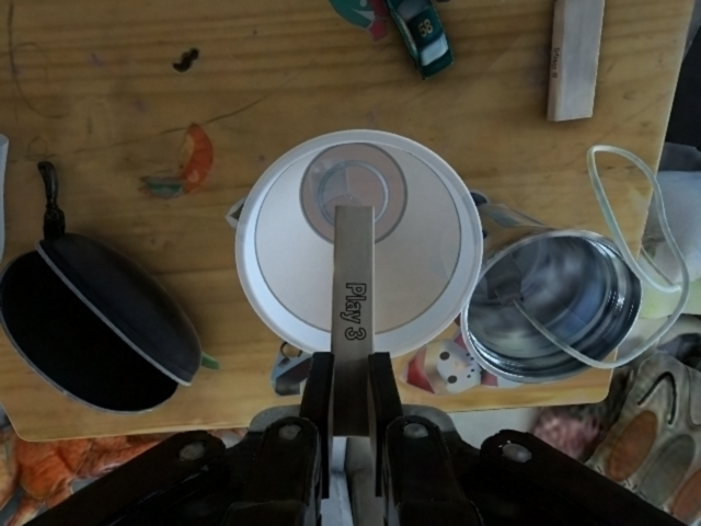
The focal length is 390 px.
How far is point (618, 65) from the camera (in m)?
0.277
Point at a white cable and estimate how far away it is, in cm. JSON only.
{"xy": [641, 273], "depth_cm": 19.6}
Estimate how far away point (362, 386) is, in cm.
11.8
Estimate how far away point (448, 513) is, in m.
0.055
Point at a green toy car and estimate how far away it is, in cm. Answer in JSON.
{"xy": [421, 25], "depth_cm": 24.8}
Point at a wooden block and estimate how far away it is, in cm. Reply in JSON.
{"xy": [579, 18], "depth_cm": 25.2}
